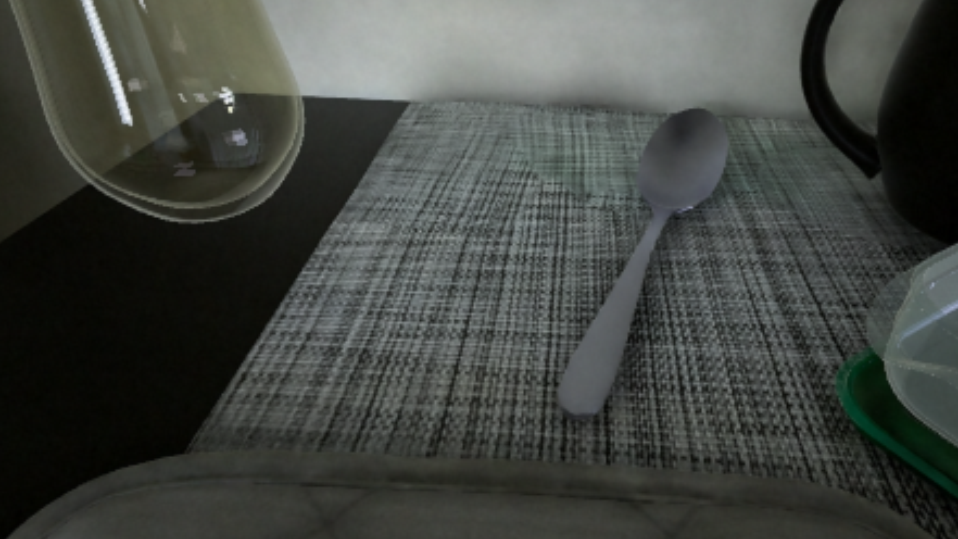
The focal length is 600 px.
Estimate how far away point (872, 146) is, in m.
0.238
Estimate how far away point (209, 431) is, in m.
0.162
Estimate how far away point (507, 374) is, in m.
0.177
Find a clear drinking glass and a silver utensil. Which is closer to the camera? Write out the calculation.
Clear drinking glass: at (190, 140), depth ~ 20.5 cm
Silver utensil: at (674, 148), depth ~ 26.6 cm
Compare the depths: 20.5 < 26.6
Closer to the camera: clear drinking glass
